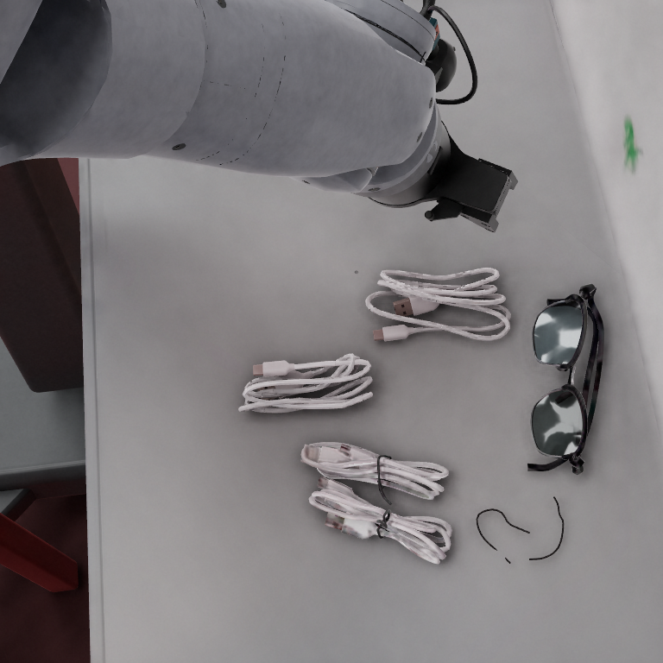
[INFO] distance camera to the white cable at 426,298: 96.5 cm
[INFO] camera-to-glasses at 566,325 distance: 94.1 cm
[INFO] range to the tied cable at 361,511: 89.6 cm
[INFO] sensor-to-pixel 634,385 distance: 94.5 cm
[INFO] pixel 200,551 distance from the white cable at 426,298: 23.9 cm
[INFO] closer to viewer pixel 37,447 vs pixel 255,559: pixel 255,559
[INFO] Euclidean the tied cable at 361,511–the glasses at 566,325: 19.5 cm
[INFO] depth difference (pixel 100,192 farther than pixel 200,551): 13.8 cm
